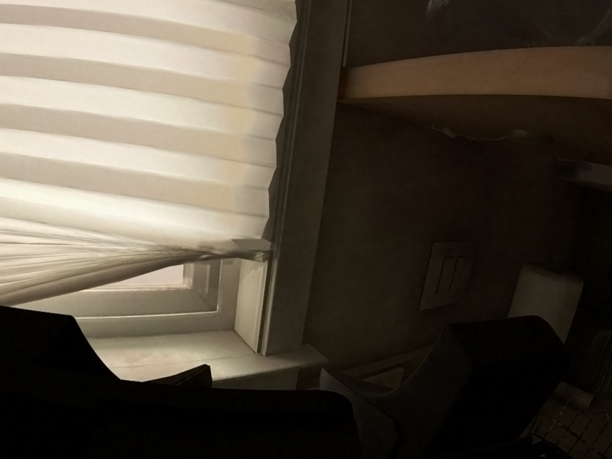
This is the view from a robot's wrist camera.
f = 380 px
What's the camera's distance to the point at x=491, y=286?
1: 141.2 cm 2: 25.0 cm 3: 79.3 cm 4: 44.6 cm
3: 79.3 cm

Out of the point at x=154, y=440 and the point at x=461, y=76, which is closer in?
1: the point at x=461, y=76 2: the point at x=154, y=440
2: the point at x=154, y=440

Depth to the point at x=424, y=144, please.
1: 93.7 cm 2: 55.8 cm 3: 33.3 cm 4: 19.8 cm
2: 55.8 cm

